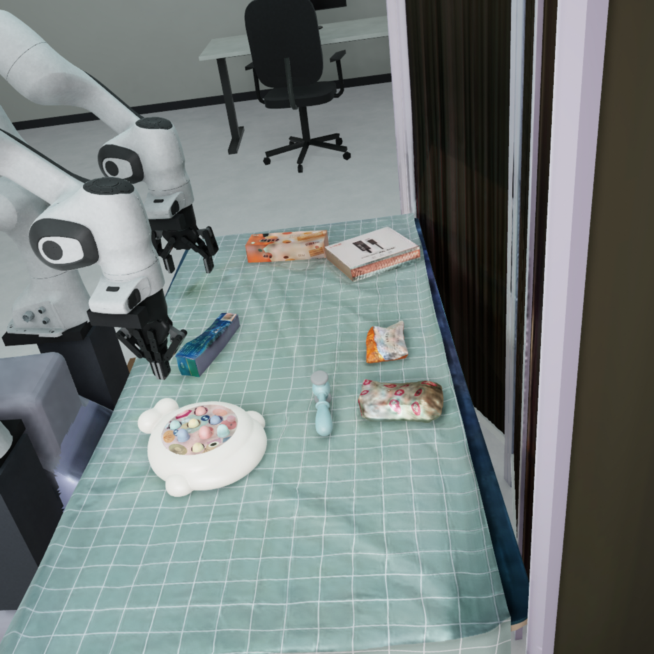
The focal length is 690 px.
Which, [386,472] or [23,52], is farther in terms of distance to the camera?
[23,52]

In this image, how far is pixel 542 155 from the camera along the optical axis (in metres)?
1.036

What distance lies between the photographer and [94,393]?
70.58 inches

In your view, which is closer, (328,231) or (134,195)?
(134,195)

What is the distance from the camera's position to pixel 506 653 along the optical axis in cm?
93.1

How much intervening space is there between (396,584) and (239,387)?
58.7cm

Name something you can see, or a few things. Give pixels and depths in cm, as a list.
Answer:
- white toy (187, 458): 119.3 cm
- orange biscuit box (310, 239): 189.6 cm
- blue toy hammer (320, 375): 130.7 cm
- blue snack package (212, 345): 151.8 cm
- brown snack bag (396, 400): 127.0 cm

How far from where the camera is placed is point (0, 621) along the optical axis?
4.915 ft

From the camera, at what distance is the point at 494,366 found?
1978mm

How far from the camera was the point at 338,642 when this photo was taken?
2.995 ft

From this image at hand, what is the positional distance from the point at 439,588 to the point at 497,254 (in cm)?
102.8

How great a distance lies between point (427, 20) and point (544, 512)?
1.470 metres

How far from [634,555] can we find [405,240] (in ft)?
3.943

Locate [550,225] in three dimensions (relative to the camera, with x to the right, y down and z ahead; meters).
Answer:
(0.156, -0.071, 0.483)

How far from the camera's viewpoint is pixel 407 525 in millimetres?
1062

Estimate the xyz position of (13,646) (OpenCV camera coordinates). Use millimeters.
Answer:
(-441, 449, 971)

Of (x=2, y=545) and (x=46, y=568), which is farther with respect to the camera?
(x=2, y=545)

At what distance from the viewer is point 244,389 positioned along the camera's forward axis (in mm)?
1426
